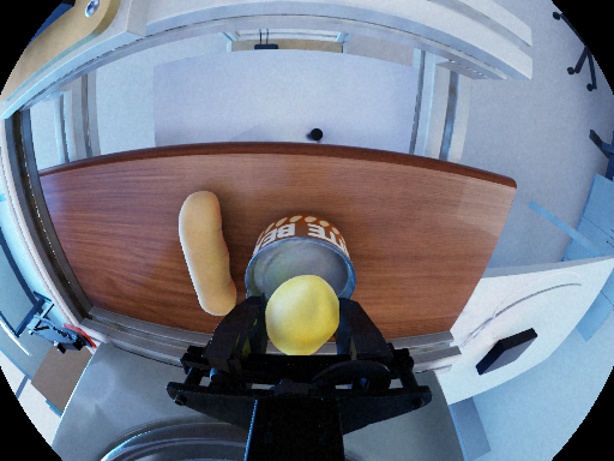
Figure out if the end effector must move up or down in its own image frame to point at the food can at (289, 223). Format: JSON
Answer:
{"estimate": "up"}
